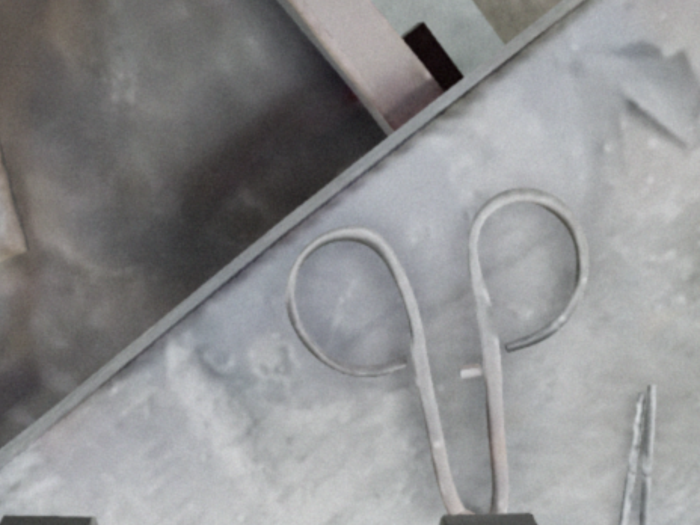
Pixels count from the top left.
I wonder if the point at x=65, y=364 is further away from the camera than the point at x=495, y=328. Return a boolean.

True

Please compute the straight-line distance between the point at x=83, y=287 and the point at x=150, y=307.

Just about 23 mm.

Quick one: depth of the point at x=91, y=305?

Roughly 370 mm from the viewpoint.

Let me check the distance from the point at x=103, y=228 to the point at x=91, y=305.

It's about 27 mm.

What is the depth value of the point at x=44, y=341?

Somewhere near 372 mm.

